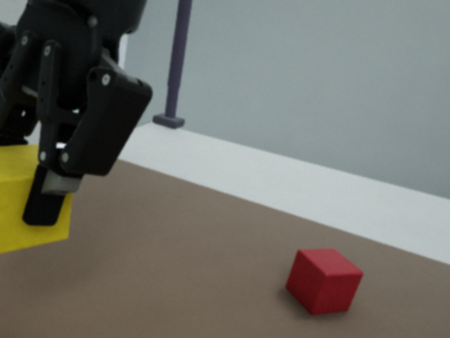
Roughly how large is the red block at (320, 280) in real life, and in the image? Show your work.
Actual size ≈ 6.8 cm
Edge pixels: (291, 268), (354, 295)
Size in pixels = √((354 - 291)² + (295 - 268)²) = 69 px
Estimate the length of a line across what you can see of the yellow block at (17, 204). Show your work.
Actual size ≈ 6.8 cm
Edge pixels: (14, 146), (21, 249)
Size in pixels = √((21 - 14)² + (249 - 146)²) = 103 px
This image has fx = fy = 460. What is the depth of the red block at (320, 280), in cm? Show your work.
Depth = focal length × actual size / size in pixels = 460 × 6.8 / 69 = 45.3 cm
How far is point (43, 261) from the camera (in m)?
0.467
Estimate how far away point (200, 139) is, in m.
1.001
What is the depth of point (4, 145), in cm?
30.1
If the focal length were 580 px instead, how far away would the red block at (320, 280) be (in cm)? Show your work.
Depth = focal length × actual size / size in pixels = 580 × 6.8 / 69 = 57.2 cm
